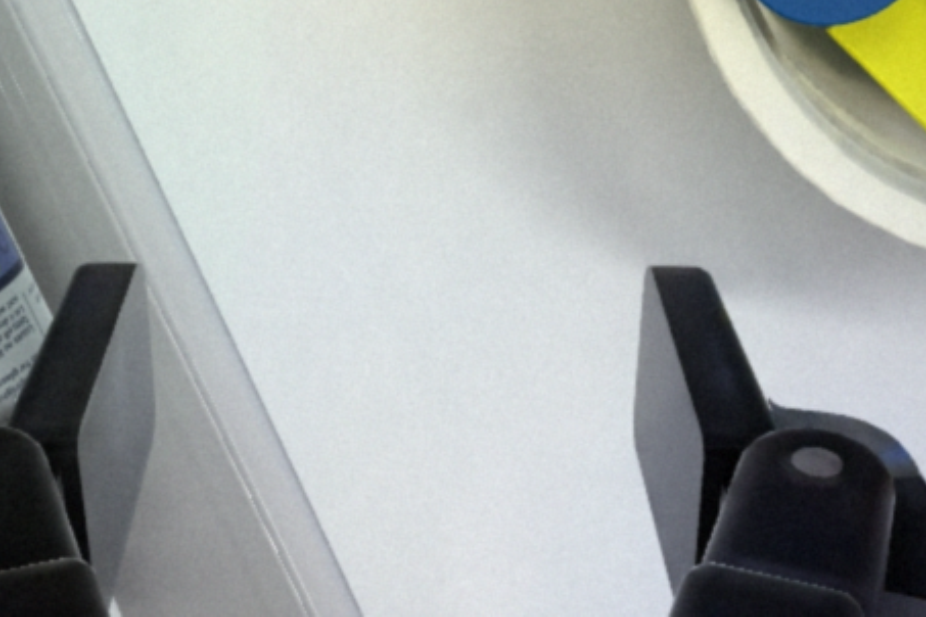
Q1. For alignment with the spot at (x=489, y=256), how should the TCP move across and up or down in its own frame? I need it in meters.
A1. right: 0.021; down: 0.059

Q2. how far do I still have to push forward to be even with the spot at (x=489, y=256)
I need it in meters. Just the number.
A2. 0.143

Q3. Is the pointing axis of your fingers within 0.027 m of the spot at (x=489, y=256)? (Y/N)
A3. N

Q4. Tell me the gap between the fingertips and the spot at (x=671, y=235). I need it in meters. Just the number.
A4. 0.168

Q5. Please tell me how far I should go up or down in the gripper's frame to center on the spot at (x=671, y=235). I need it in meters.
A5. down: 0.056

